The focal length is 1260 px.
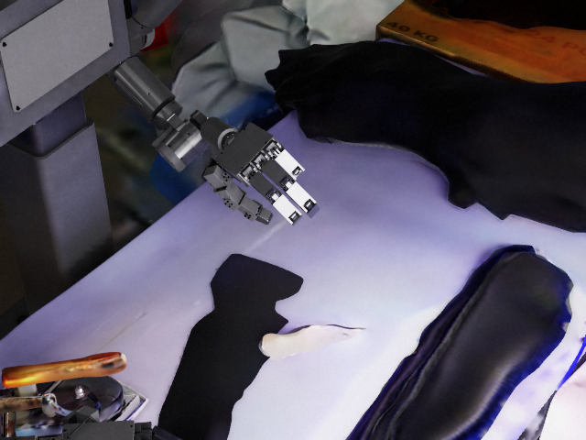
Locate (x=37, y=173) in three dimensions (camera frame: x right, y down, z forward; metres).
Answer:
(-0.435, -0.079, 2.147)

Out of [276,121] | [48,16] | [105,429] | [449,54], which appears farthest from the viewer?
[276,121]

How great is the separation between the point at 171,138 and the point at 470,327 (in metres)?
0.676

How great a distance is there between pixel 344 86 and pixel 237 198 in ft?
1.424

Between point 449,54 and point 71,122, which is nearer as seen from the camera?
point 71,122

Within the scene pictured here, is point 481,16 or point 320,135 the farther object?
point 481,16

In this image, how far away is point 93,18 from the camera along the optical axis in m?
2.063

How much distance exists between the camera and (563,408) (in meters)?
1.987

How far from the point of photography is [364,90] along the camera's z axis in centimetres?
251.5

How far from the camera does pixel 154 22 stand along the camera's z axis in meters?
2.386

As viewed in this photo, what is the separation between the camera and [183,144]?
2359mm

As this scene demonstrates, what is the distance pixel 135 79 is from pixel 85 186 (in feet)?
0.826

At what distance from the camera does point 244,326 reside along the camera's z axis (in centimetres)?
214.2

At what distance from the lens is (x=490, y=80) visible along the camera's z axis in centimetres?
254.2

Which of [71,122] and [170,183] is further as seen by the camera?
[170,183]

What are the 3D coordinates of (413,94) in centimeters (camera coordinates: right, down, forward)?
(23.8, -24.7, 248.7)

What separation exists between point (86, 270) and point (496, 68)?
98.9cm

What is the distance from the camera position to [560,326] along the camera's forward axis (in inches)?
83.25

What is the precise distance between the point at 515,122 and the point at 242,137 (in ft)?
1.811

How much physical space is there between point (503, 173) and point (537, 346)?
418mm

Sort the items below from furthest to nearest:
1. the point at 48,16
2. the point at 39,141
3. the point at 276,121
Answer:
1. the point at 276,121
2. the point at 39,141
3. the point at 48,16

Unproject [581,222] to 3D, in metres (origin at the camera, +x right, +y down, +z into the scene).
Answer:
(0.530, 0.004, 2.310)

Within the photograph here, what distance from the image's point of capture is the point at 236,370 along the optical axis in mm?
2067
